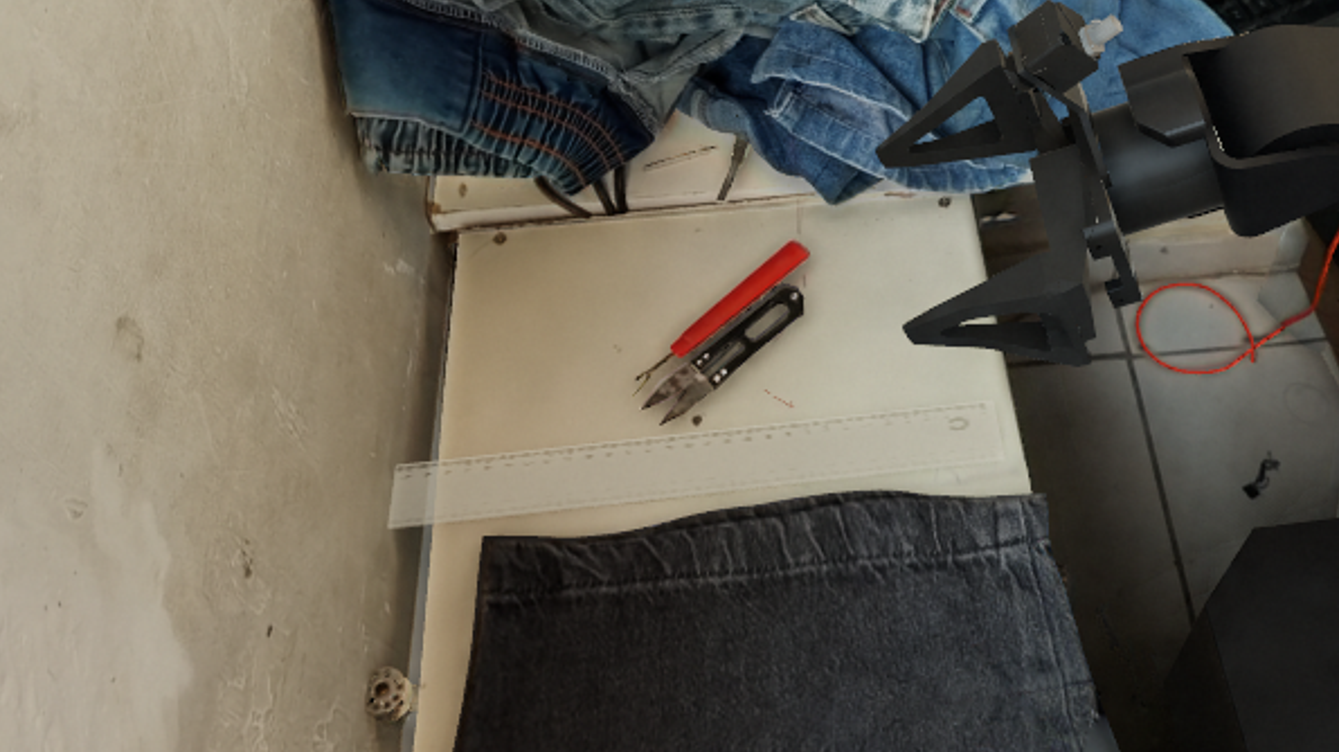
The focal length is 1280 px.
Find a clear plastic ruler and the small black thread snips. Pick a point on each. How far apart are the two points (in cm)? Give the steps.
Clear plastic ruler: pixel (523, 473), depth ≈ 63.4 cm
Small black thread snips: pixel (793, 298), depth ≈ 68.9 cm
Gap across the image ≈ 15.6 cm
Depth gap = 68.9 - 63.4 = 5.5 cm
Total distance = √(gap across the image² + depth gap²) = √(15.6² + 5.5²) = 16.5 cm
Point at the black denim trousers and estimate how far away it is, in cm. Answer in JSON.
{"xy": [885, 615], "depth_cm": 58.4}
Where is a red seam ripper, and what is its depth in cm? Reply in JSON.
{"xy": [748, 296], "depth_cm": 68.5}
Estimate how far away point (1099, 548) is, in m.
1.375
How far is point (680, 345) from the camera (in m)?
0.668
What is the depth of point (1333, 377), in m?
1.493
